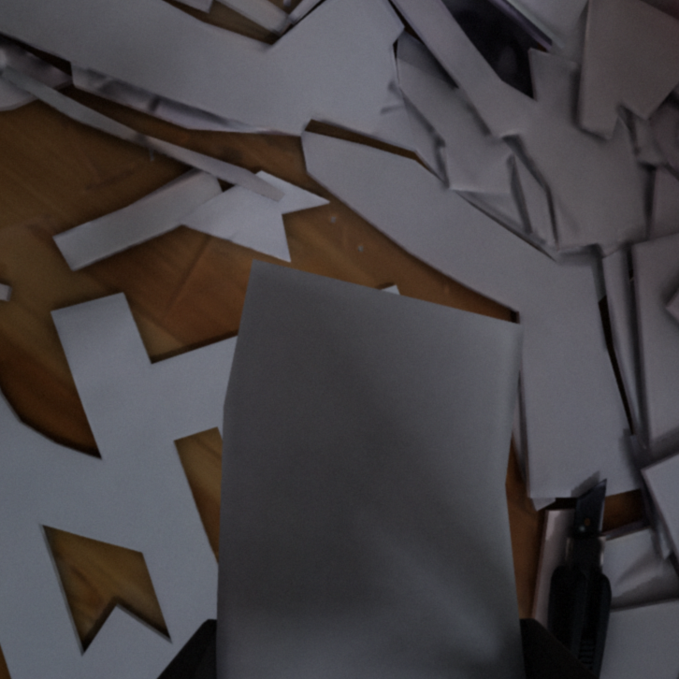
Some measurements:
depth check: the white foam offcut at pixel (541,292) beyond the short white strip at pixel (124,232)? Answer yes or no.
yes

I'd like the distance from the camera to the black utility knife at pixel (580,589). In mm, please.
236 millimeters

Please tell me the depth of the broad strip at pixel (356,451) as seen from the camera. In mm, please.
80 millimeters

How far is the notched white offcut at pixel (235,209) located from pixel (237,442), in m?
0.193 meters

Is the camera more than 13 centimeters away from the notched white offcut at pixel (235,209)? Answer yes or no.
yes

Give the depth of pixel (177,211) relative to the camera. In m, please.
0.239 meters

